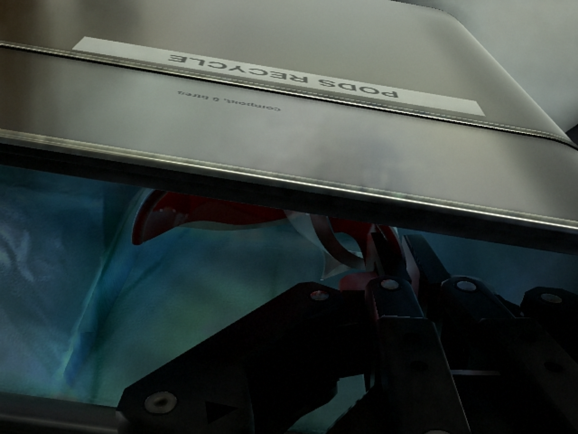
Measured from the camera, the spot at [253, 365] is 9.8 cm away.
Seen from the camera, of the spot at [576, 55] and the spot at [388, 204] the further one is the spot at [576, 55].
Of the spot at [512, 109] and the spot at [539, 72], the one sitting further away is the spot at [539, 72].
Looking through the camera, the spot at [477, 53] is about 21.0 cm away.
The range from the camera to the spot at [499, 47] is 29.1 cm.
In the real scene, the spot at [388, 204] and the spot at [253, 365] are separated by 4.3 cm, point to point.
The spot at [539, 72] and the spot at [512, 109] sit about 16.9 cm from each other.
